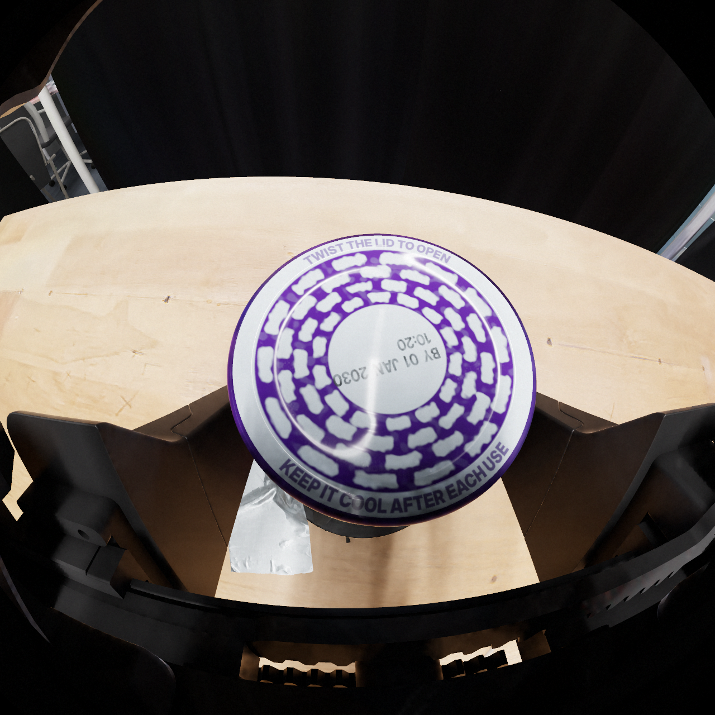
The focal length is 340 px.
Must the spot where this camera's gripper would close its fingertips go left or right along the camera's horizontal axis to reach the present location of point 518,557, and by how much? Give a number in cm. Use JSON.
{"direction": "right", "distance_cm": 9.5}

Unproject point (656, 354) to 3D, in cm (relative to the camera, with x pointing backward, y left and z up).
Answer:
(-22.4, -27.4, 0.2)

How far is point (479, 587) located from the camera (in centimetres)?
15.9

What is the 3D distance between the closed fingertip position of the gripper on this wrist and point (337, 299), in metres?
0.047

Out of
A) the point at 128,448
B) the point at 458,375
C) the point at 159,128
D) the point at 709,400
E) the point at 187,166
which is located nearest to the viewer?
the point at 128,448

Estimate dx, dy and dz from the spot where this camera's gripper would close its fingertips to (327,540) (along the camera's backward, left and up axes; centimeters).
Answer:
(-5.7, 2.0, -9.3)

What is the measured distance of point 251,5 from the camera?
10.12 inches

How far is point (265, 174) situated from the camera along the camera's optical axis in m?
0.566

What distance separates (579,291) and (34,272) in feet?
1.817

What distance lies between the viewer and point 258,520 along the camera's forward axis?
0.173m

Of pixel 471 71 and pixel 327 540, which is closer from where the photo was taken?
pixel 327 540

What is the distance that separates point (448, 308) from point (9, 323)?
1.366 feet

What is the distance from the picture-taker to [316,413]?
6.2 cm

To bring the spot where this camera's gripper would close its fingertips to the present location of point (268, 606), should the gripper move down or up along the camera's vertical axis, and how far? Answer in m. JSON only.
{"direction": "down", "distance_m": 0.026}

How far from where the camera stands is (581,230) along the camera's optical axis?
10.95 inches

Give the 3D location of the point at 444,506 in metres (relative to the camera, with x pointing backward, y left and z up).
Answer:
(-0.054, -0.015, -0.026)

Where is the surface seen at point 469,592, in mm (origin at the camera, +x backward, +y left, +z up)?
(-158, -66, -138)

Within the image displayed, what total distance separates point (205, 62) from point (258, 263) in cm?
42.7

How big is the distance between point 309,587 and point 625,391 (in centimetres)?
26.8

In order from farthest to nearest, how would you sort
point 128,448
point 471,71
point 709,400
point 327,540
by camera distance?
1. point 471,71
2. point 709,400
3. point 327,540
4. point 128,448

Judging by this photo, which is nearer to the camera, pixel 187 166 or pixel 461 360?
pixel 461 360

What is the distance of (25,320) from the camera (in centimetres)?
22.0

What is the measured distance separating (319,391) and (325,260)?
31 mm

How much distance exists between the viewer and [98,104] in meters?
0.356

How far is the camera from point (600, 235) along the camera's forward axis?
278 mm

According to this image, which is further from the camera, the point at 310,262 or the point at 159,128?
the point at 159,128

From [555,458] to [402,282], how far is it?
2.16 inches
